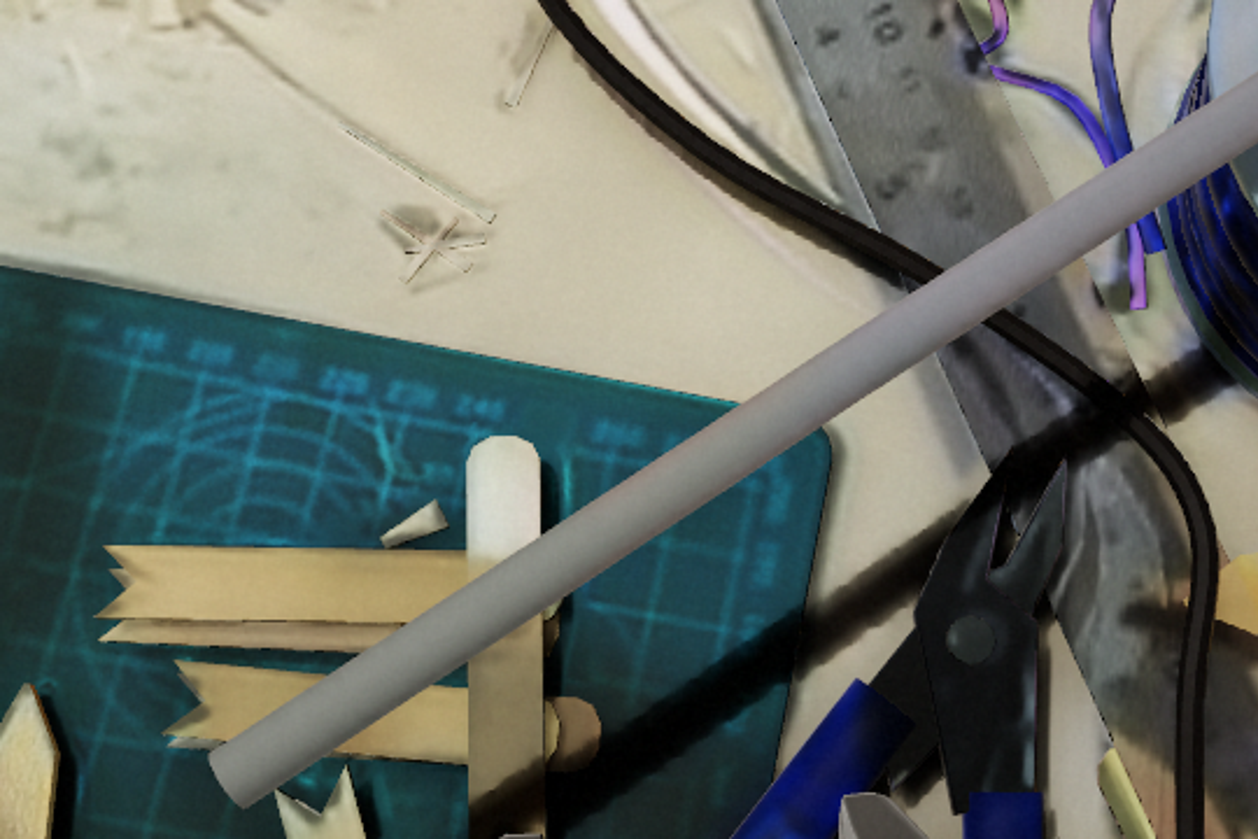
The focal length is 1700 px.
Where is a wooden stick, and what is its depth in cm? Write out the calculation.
Pixel: (578, 725)
Edges: (573, 697), (573, 773)
Apparent size = 773 - 697 = 76 px
True size ≈ 1.0 cm
Distance = focal length × true size / apparent size = 1700 × 1.0 / 76 = 22.4 cm
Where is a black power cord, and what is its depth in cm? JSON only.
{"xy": [1196, 504], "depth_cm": 23.1}
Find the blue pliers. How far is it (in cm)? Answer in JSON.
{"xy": [926, 704], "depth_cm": 22.6}
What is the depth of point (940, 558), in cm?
23.0
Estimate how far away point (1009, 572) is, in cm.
23.0
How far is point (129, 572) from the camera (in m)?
0.235
